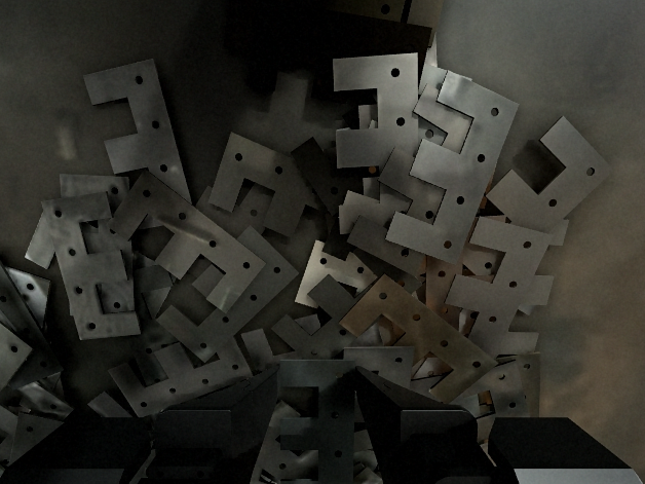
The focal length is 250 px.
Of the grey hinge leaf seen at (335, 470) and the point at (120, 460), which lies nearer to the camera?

the point at (120, 460)

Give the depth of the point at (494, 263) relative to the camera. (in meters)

0.168 meters

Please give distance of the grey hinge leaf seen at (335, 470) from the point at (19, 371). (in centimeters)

24.4 centimeters

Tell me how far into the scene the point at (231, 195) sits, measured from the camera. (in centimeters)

16.6 centimeters

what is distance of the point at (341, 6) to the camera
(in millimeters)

145 millimeters

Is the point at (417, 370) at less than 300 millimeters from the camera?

yes

